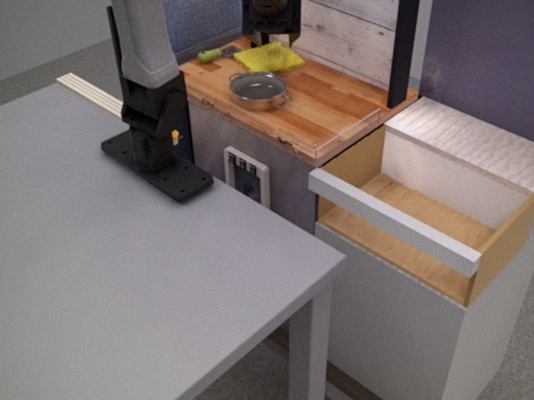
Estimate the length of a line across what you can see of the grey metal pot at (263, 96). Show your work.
True size ≈ 9.9 cm
Edges: (231, 93), (286, 88)
Size in the image = √((286 - 231)² + (93 - 88)²) = 55 px
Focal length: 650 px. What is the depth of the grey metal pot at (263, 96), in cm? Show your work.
Depth = focal length · true size / size in the image = 650 · 9.9 / 55 = 117.0 cm
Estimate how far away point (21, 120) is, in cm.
110.3
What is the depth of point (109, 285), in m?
0.820
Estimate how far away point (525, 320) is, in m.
1.979
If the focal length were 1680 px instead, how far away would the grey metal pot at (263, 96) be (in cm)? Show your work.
Depth = focal length · true size / size in the image = 1680 · 9.9 / 55 = 302.4 cm
